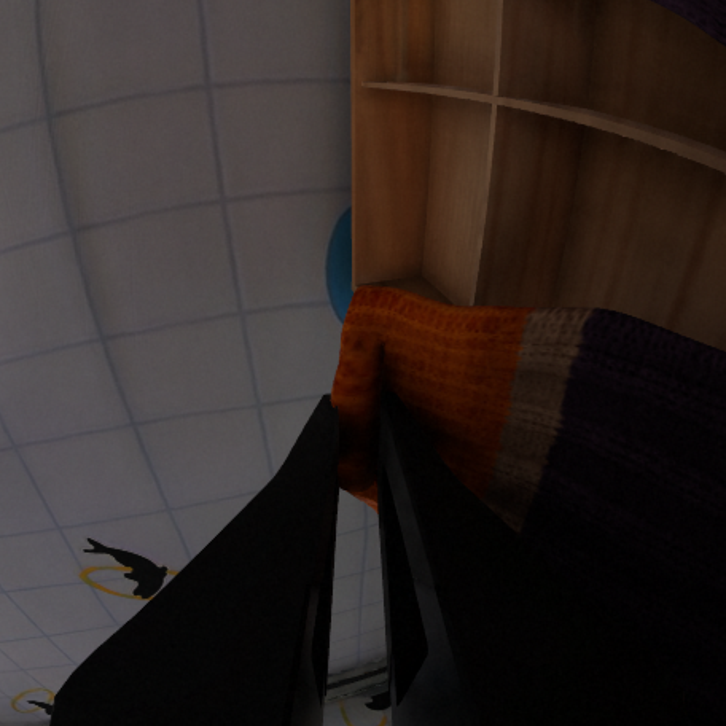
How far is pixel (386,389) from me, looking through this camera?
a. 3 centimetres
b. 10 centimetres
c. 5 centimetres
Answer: b
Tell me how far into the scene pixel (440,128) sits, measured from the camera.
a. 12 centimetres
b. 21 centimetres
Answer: b
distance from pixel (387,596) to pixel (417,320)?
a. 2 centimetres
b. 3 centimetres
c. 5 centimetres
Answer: c
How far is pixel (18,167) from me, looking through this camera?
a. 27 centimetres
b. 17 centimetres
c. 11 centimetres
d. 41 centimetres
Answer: b
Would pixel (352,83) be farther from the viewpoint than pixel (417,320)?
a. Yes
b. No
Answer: a
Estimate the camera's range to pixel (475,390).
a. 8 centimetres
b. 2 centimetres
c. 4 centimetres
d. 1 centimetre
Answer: a
